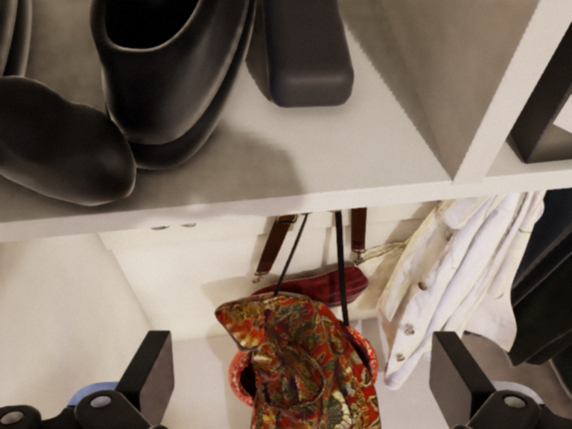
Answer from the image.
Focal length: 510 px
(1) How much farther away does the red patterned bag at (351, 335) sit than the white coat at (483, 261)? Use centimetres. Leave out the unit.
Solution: 20.2
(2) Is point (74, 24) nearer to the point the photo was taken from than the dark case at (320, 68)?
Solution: no
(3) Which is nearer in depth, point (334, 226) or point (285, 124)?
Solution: point (285, 124)
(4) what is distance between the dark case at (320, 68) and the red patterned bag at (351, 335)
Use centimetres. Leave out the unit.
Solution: 74.2
